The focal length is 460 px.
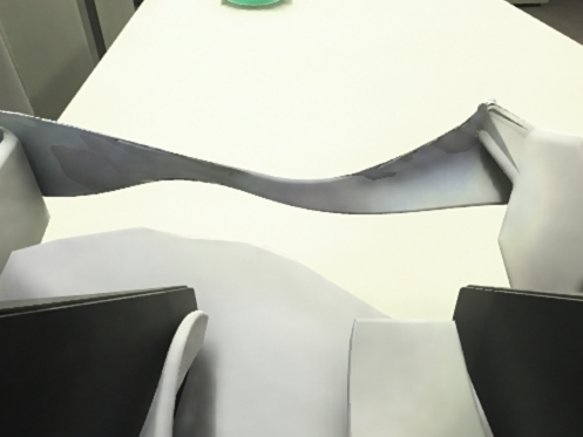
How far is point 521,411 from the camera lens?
74mm

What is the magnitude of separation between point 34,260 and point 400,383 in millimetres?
96

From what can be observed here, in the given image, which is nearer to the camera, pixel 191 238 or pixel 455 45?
pixel 191 238

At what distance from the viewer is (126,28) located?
0.792 metres

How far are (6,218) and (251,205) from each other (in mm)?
262

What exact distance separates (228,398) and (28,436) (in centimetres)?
5.5

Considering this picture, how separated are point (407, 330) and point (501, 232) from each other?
9.3 cm

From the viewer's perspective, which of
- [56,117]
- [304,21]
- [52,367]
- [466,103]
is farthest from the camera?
[56,117]

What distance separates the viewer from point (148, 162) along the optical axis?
0.167 metres

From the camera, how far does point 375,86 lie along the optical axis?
603mm

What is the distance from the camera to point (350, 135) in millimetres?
500

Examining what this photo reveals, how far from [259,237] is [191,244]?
21.6cm

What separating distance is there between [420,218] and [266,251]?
250 millimetres

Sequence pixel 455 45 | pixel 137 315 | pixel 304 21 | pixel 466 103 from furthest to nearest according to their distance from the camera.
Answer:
1. pixel 304 21
2. pixel 455 45
3. pixel 466 103
4. pixel 137 315

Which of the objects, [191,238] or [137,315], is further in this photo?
[191,238]

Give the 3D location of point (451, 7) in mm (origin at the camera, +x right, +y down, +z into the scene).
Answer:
(325, -430, 911)

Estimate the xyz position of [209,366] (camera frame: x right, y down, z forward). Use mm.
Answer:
(-18, 32, 104)

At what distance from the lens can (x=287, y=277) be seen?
0.504 feet

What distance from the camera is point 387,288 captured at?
12.91 inches

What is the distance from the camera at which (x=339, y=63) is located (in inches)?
26.21

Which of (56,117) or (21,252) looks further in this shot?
(56,117)

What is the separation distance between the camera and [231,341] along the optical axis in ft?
0.373

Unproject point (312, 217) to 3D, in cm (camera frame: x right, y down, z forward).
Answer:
(1.8, -0.2, 39.0)
